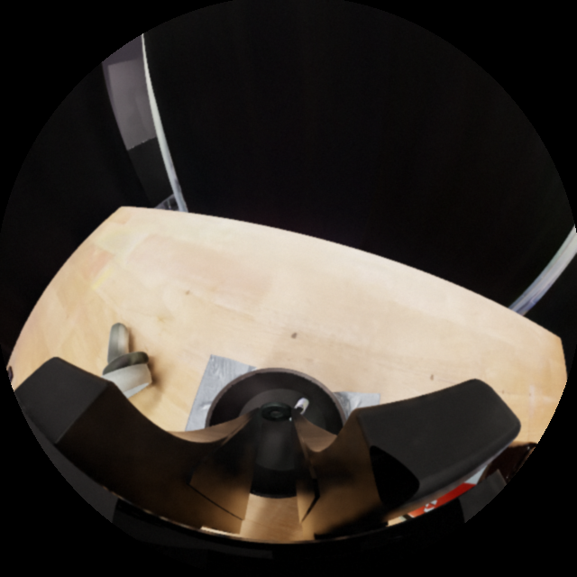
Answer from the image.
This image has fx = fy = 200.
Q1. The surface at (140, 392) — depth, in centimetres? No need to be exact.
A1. 15 cm

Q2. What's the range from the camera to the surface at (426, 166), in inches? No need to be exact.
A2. 13 in

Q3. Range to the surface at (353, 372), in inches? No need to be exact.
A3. 7 in

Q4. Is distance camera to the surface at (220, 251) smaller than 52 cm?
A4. Yes

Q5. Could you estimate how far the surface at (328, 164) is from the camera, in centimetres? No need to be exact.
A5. 39 cm

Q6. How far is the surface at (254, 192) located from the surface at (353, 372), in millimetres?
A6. 566 mm

